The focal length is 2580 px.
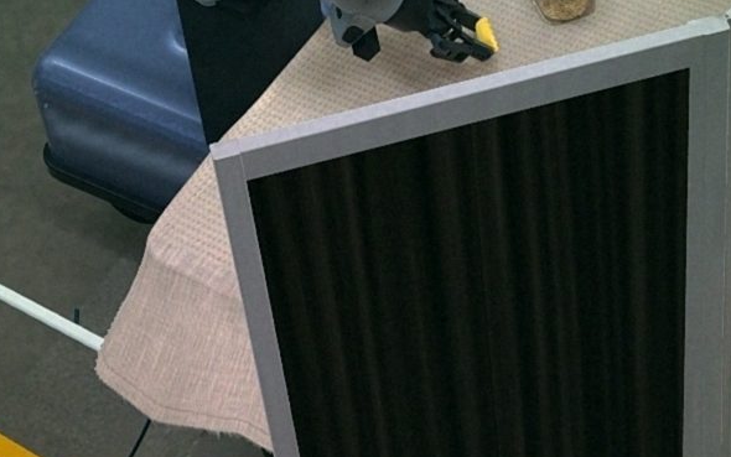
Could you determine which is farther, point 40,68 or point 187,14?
point 40,68

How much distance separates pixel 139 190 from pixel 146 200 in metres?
0.02

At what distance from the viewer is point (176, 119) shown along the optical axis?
3.85m

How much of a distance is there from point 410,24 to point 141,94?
0.73m

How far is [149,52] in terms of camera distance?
3.94 m

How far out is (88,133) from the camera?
396.6cm

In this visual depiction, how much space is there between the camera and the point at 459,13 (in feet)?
11.01

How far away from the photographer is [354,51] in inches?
129.20

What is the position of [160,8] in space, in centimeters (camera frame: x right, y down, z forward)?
(-31.9, -34.3, 400.0)

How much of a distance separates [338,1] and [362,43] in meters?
0.08

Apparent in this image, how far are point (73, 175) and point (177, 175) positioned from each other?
232 millimetres

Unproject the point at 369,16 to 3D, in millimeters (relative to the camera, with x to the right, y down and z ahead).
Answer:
(5, -266, 3239)

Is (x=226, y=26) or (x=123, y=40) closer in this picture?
(x=226, y=26)

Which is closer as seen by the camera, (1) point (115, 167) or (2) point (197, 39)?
(2) point (197, 39)

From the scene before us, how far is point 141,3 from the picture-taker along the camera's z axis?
401.0 centimetres

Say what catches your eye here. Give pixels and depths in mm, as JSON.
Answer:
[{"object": "glass jar", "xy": [550, 10], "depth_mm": 3385}]

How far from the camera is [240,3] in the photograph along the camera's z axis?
3.47m

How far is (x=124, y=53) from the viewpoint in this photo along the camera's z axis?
3.94 meters
